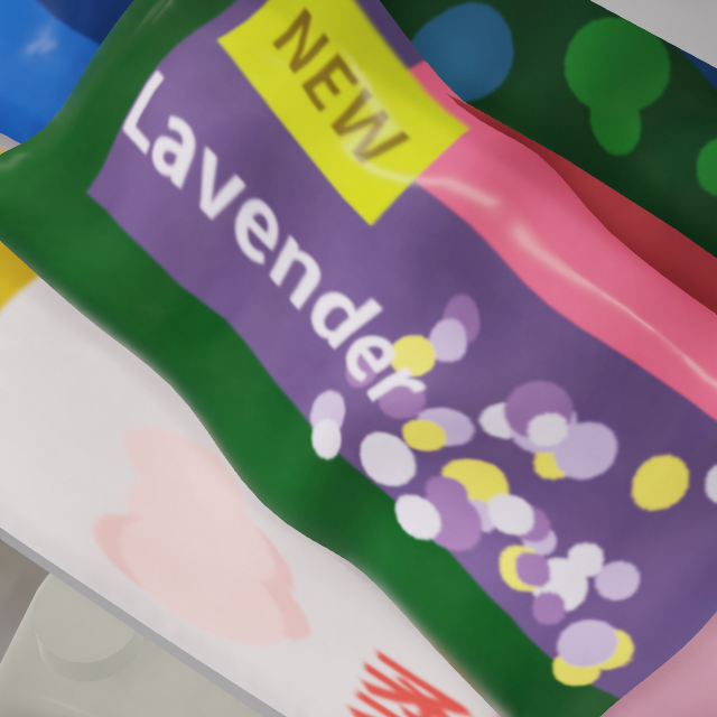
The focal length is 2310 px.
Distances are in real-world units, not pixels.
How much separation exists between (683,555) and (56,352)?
0.624ft

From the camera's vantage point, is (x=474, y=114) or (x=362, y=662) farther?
(x=362, y=662)

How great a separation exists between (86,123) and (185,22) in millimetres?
33

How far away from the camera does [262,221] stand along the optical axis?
531 mm

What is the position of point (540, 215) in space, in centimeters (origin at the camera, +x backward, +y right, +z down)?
(-52.3, 4.1, -3.2)

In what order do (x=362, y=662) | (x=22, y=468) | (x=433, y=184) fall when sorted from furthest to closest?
1. (x=22, y=468)
2. (x=362, y=662)
3. (x=433, y=184)

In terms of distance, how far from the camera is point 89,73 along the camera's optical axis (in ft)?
1.764

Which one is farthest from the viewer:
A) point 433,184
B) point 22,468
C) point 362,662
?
point 22,468

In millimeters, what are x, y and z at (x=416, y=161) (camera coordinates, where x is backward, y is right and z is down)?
(-521, 13, -44)

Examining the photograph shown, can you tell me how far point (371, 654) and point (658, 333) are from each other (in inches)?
5.15

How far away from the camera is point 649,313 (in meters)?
0.525

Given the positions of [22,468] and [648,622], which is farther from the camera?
[22,468]

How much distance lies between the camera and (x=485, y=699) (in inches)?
22.93

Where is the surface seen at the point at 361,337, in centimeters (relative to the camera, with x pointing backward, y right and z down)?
(-53.7, 0.1, -0.5)

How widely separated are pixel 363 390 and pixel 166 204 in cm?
6.3

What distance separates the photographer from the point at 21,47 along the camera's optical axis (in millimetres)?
591

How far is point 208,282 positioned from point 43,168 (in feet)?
0.157

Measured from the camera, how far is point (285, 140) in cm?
52.3

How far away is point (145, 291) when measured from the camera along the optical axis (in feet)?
1.778

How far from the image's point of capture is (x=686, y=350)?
0.522 m

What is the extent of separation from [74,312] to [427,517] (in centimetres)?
13.0

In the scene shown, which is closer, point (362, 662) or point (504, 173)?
point (504, 173)

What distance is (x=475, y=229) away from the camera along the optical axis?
1.712ft
